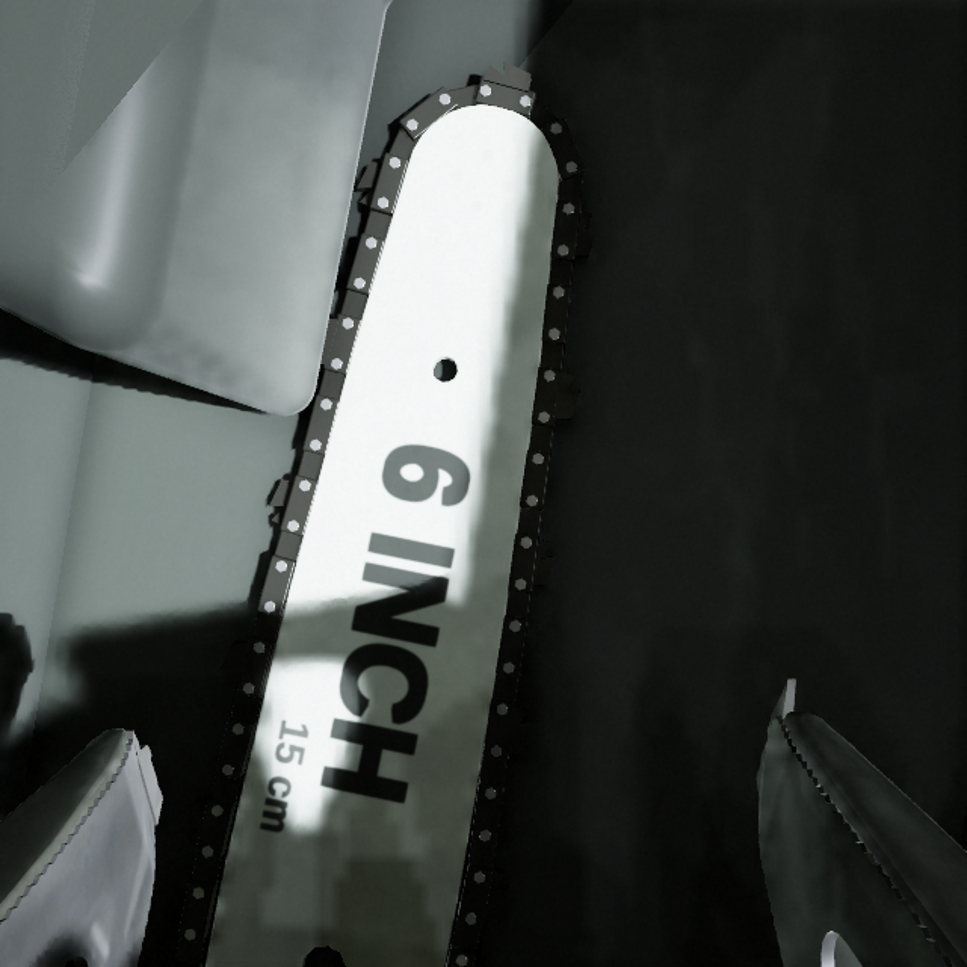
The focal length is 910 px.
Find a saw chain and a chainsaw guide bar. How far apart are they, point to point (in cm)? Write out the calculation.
Saw chain: at (245, 680), depth ≈ 14.2 cm
Chainsaw guide bar: at (393, 556), depth ≈ 14.1 cm
Difference across the image ≈ 3.0 cm
Depth difference = 14.2 - 14.1 = 0.1 cm
Distance = √(difference across the image² + depth difference²) = √(3.0² + 0.1²) = 3.0 cm
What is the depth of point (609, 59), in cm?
14.6
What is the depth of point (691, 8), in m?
0.14
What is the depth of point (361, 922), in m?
0.14
